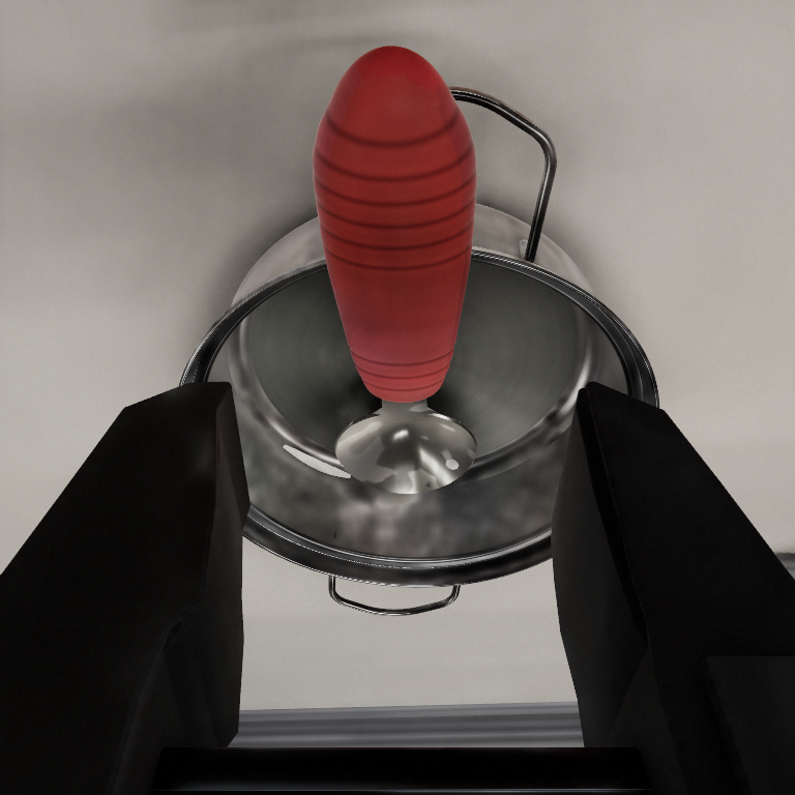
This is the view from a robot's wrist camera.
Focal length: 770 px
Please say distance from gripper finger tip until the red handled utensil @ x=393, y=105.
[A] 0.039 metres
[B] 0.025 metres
A
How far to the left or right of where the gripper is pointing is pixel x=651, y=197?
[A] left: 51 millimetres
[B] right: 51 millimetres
B
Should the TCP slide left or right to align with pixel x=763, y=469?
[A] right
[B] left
A
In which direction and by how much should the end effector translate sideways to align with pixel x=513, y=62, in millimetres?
Right: 20 millimetres.
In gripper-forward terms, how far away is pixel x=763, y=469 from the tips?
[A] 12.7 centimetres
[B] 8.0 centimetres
B
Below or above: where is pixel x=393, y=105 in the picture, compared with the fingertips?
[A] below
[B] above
B
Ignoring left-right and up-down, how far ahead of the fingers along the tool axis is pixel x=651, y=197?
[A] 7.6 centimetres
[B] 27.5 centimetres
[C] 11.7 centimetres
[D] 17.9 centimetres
A
